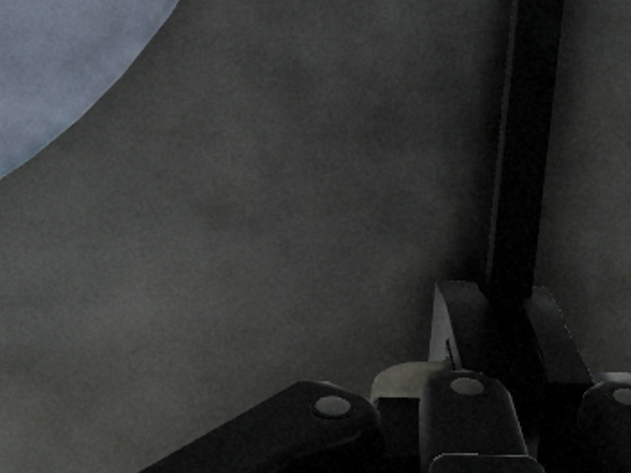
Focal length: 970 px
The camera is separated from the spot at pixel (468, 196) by 165 mm.
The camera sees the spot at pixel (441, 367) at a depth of 140 mm.
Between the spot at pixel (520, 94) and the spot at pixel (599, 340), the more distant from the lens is the spot at pixel (599, 340).
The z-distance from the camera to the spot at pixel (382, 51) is 153 mm.
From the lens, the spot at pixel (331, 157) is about 157 mm away.
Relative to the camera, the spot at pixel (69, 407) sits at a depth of 164 mm.
